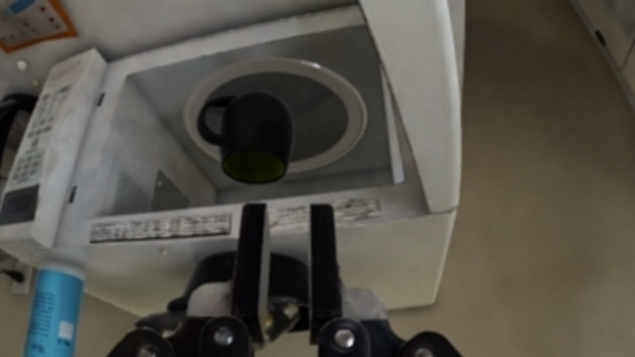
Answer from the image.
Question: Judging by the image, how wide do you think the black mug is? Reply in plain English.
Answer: The black mug has a width of 4.2 inches.

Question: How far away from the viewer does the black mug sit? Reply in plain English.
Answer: From where the picture was taken, the black mug is about 21.1 inches away.

